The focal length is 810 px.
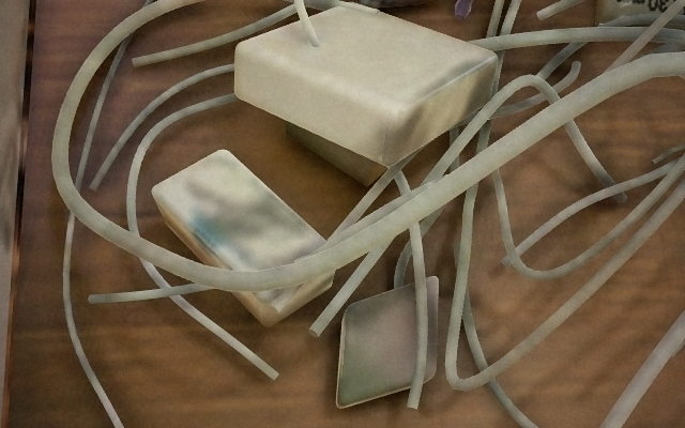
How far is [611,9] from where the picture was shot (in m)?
0.348

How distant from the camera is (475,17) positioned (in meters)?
0.347

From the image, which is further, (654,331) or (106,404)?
(654,331)

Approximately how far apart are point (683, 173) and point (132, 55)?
0.758ft

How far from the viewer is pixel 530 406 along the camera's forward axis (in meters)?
0.298

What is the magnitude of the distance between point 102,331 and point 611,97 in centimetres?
22.5

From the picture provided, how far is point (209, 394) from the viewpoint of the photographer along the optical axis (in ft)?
0.959

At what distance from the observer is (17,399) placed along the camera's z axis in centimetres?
28.8

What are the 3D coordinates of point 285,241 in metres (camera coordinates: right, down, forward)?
(-0.019, 0.009, 0.263)

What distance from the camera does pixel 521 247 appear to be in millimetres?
300

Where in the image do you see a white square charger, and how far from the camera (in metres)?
[399,69], 0.275 metres

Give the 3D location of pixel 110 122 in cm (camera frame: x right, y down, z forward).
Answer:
(-9.3, -3.7, 32.3)

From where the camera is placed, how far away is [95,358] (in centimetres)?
29.4

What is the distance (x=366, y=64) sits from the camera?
27.5 centimetres

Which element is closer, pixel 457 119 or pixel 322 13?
pixel 457 119

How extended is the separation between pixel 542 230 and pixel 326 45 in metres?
0.104

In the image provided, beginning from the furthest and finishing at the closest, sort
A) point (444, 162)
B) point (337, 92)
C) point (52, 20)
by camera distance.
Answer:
point (52, 20), point (444, 162), point (337, 92)

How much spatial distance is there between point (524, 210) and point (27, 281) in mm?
193
